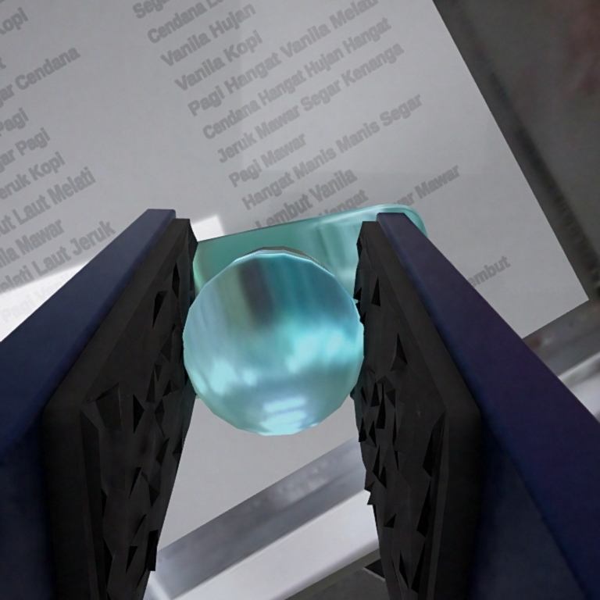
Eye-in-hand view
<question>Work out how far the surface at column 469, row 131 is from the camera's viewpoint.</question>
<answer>8.3in</answer>
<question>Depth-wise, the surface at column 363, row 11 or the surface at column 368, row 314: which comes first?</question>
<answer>the surface at column 368, row 314</answer>
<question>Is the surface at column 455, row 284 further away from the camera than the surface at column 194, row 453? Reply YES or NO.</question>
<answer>NO</answer>
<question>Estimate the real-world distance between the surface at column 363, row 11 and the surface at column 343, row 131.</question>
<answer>1.4in</answer>
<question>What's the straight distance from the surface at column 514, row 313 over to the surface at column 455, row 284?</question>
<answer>6.5in</answer>
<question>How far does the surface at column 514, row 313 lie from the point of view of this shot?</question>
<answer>8.6in</answer>
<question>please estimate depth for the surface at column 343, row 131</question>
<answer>8.3in</answer>
